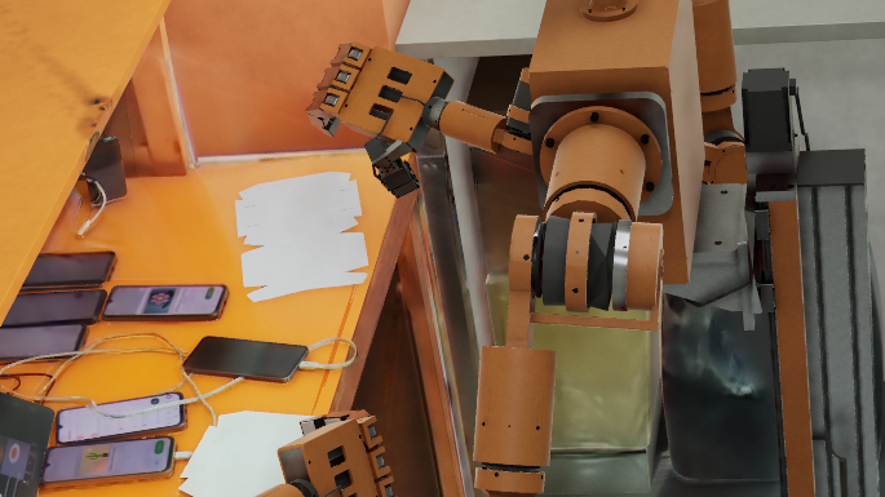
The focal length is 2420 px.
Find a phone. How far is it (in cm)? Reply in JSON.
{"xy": [193, 301], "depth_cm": 342.4}
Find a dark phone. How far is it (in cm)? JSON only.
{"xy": [32, 313], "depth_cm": 345.1}
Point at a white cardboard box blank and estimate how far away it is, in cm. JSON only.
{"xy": [301, 221], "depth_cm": 358.0}
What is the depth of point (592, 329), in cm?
407.8
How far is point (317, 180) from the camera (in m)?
3.674
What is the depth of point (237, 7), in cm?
361.4
